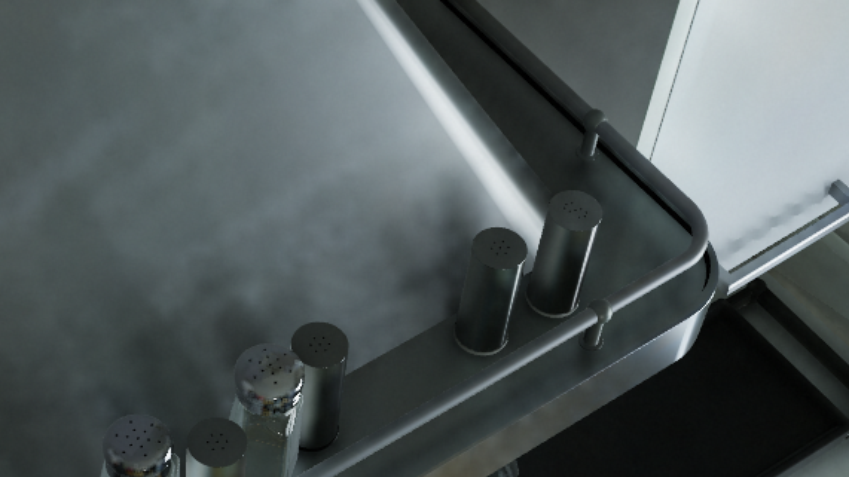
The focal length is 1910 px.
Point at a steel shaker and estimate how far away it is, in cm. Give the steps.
Location: (482, 321)
Edges: (464, 285), (515, 297)
Size in pixels = √((515 − 464)² + (297 − 285)²) = 52 px
Real size ≈ 3.0 cm
Depth = focal length × real size / size in pixels = 1910 × 3.0 / 52 = 110.2 cm
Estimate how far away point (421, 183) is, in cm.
111.0
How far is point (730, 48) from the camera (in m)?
1.305
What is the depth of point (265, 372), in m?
0.999
